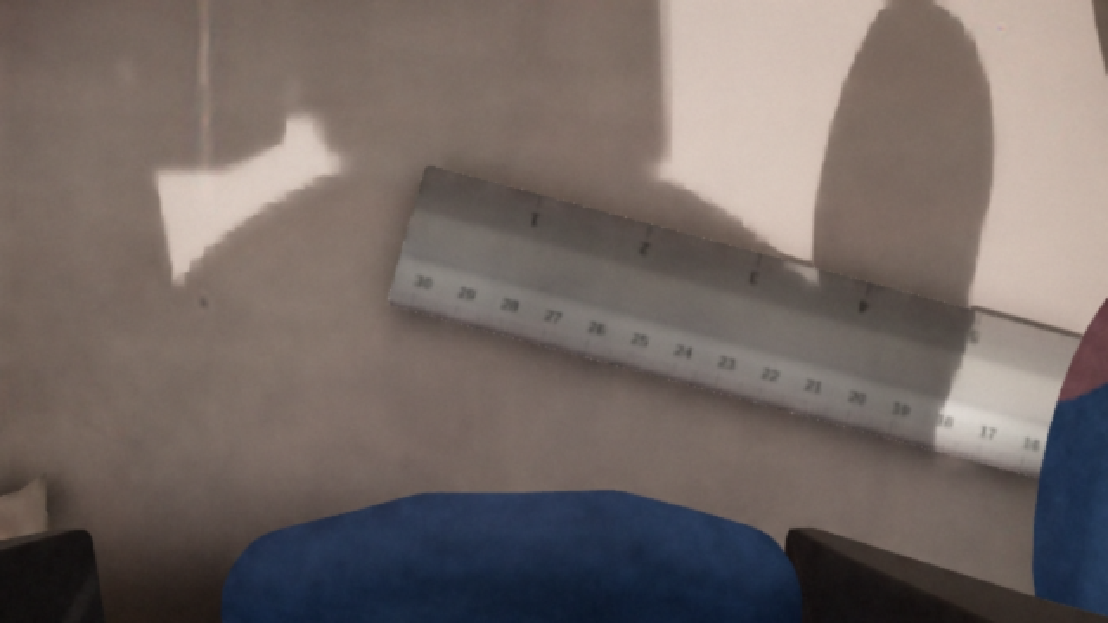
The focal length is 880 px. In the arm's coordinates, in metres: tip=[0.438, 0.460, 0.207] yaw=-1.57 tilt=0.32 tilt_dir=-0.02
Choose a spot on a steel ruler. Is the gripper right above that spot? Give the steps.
Steel ruler: pixel (580, 284)
Going straight down, the gripper lands at: (501, 455)
Offset right in the image ≈ 0.017 m
Offset up in the image ≈ 0.038 m
Image right, in the arm's axes = (cos(yaw), sin(yaw)) = (cos(-1.57), sin(-1.57)) = (0.001, -1.000)
Image up, in the arm's axes = (-sin(yaw), cos(yaw)) = (1.000, 0.001)
Move = offset right × image right + offset up × image up = 0.017 × (0.001, -1.000) + 0.038 × (1.000, 0.001) = (0.038, -0.017) m
Goal = tip + move = (0.438, 0.460) + (0.038, -0.017) = (0.476, 0.443) m
Length of the move = √(0.038² + (-0.017)²) = 0.042 m
Lined up (within 0.02 m)? 0.042 ≥ 0.02, so no
